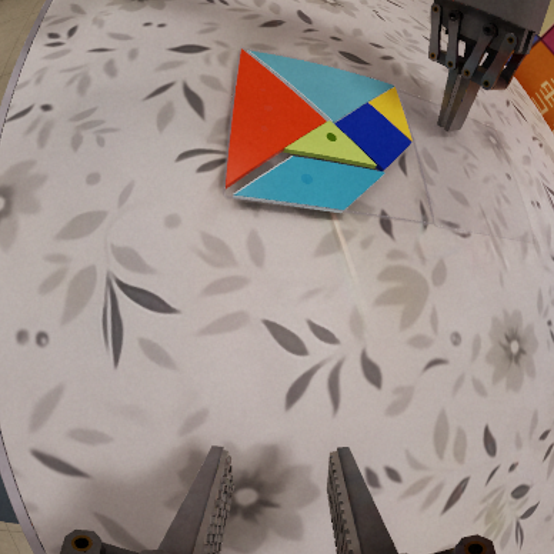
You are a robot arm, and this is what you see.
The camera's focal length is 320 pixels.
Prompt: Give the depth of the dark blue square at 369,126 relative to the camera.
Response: roughly 0.218 metres

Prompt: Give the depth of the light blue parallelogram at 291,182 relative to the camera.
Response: roughly 0.187 metres

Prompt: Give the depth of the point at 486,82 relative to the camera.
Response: roughly 0.182 metres

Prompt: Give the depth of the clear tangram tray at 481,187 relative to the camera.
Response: roughly 0.244 metres

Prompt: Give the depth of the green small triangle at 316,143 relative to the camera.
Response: roughly 0.201 metres

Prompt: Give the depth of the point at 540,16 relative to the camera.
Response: roughly 0.120 metres

